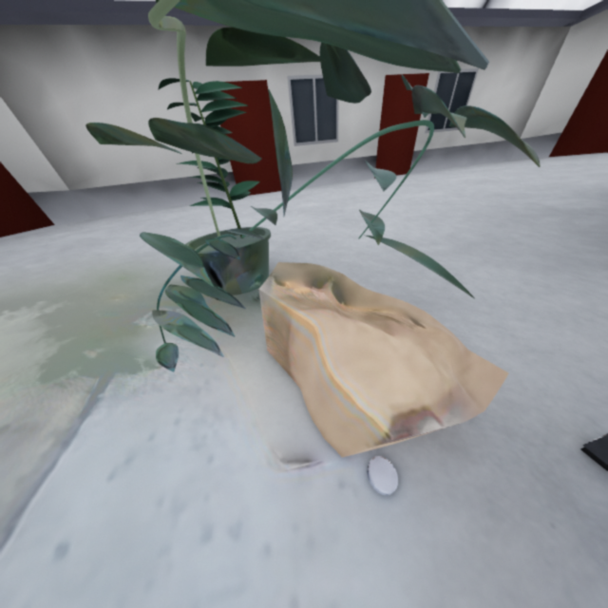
Question: Quick one: depth of the white bottle cap at (376, 469)? (in centimeters) Roughly is fine. Say it as you would aloud.
Answer: Twenty-five centimetres.

Question: Q: distance between the spot at (361, 329) and the brown paper bag at (420, 379)? (in centimeters) Roughly is fine. Say it as you would aloud.
Answer: Nine centimetres.

Question: Given the spot at (361, 329) and the brown paper bag at (420, 379), return the one closer to the camera.
Answer: The brown paper bag at (420, 379).

